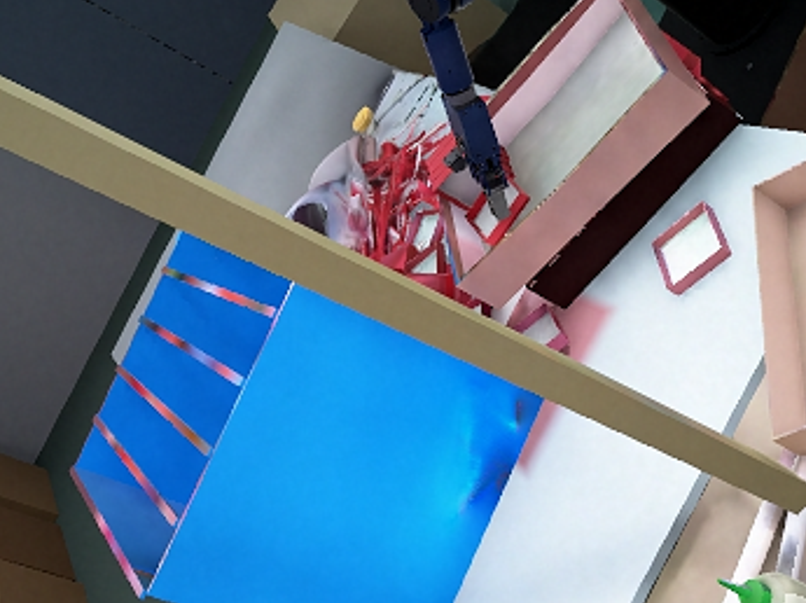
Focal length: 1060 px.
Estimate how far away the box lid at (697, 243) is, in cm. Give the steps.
Physical span ≈ 9.9 cm
Endpoints: (661, 271), (719, 226)
Span in pixels = √((719 - 661)² + (271 - 226)²) = 73 px
Distance = focal length · physical span / span in pixels = 1060 · 9.9 / 73 = 143.8 cm
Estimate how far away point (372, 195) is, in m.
2.119
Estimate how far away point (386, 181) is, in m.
2.152
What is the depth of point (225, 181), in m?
3.106
